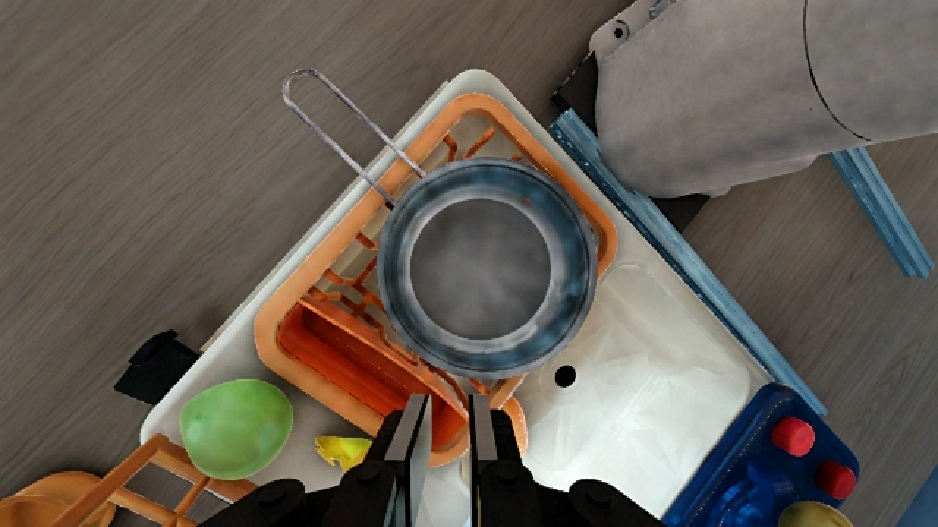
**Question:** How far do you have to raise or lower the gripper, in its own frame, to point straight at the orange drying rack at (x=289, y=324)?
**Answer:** Moving 2.4 centimeters up aligns it.

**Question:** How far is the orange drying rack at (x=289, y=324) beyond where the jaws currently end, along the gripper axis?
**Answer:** 4.7 centimeters in the pointing direction.

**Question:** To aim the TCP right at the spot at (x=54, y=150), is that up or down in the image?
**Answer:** Up.

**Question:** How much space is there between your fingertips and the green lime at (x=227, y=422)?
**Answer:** Around 8.0 centimeters to the green lime at (x=227, y=422).

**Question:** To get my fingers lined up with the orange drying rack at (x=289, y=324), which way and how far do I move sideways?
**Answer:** 7.8 centimeters left, roughly.

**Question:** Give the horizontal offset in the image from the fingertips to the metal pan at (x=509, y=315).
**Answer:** My estimate is 2.8 centimeters right.

